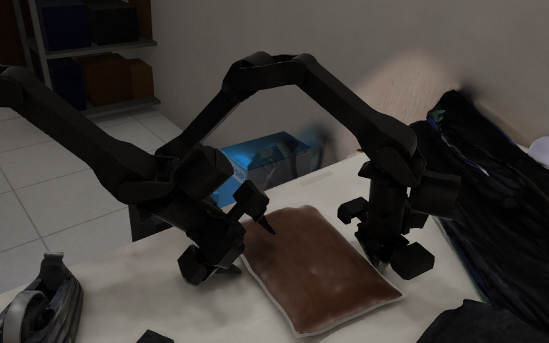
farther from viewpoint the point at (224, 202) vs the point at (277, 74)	the point at (224, 202)
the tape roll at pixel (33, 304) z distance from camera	57.8 cm
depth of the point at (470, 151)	115.6 cm
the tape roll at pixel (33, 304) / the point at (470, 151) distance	104.4 cm
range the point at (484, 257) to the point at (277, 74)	46.7 cm
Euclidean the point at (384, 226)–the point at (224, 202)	124.5 cm
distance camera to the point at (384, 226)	69.7 cm
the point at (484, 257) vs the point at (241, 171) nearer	the point at (484, 257)
